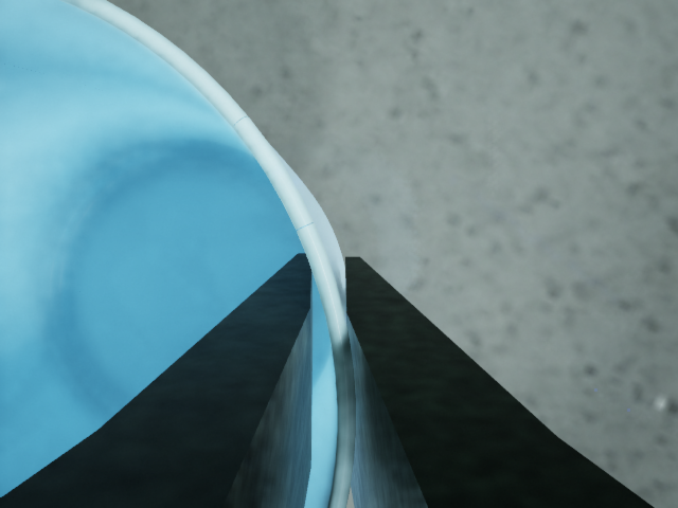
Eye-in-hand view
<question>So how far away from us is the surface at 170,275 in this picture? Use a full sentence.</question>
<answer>Relative to the camera, the surface at 170,275 sits at a depth of 15.2 cm.</answer>
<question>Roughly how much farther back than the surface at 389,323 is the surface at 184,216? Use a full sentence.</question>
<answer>From the camera, the surface at 184,216 is more distant than the surface at 389,323 by 8.4 cm.</answer>
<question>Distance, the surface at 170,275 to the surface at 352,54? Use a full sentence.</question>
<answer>The direct distance between the surface at 170,275 and the surface at 352,54 works out to 7.0 cm.</answer>
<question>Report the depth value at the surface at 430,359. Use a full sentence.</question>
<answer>The image puts the surface at 430,359 at a depth of 6.0 cm.</answer>
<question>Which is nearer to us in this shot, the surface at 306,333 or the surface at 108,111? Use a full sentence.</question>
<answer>Weighing the surface at 306,333 against the surface at 108,111 for camera distance, the nearer is the surface at 306,333.</answer>
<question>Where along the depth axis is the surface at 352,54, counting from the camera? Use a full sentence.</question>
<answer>Seen from the camera, the surface at 352,54 lies at a depth of 18.7 cm.</answer>
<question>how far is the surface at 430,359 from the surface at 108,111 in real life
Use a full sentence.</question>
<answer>The segment joining the surface at 108,111 and the surface at 430,359 has a length of 8.2 cm.</answer>
